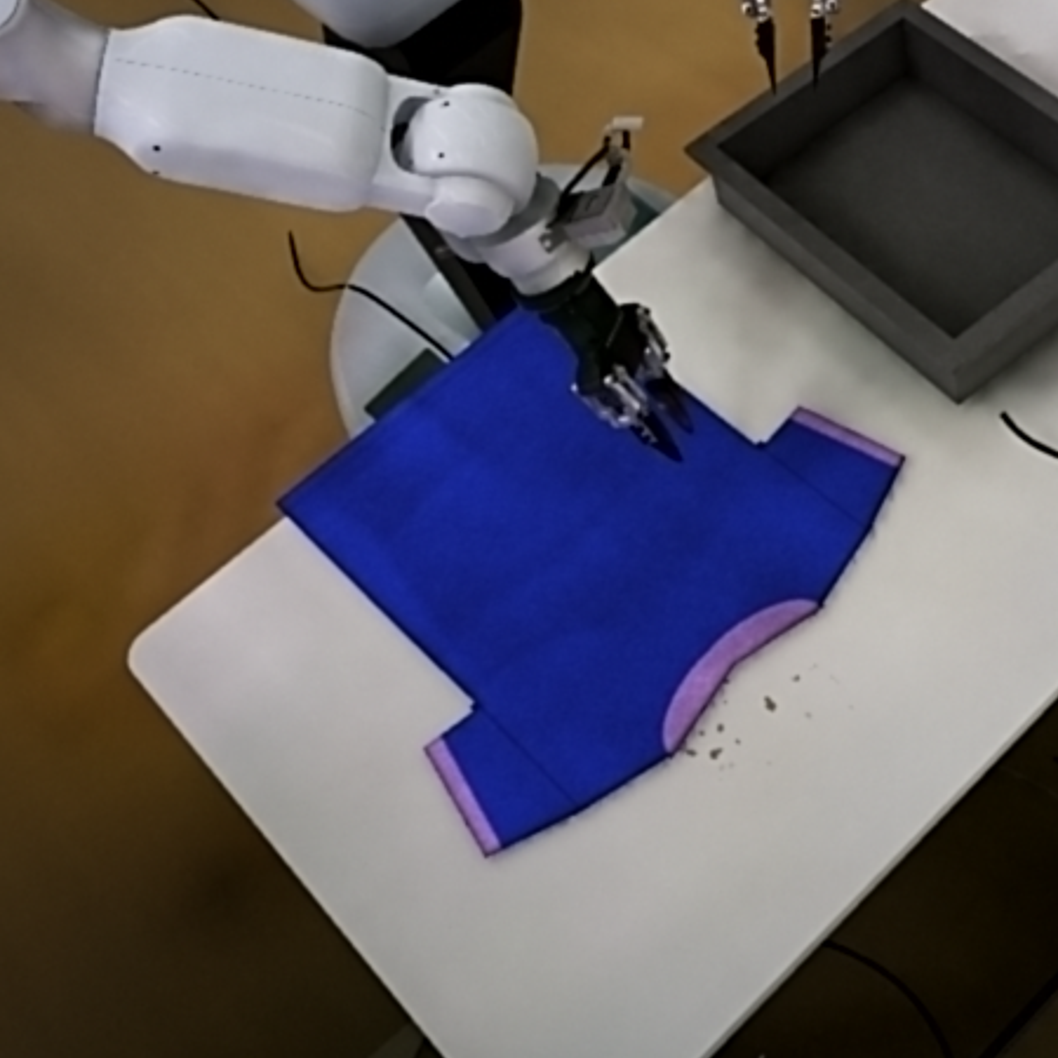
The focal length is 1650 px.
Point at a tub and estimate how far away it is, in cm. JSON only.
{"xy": [913, 123], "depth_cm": 160.1}
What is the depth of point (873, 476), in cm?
137.1
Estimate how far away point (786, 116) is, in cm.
155.9
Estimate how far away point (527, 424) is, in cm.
145.9
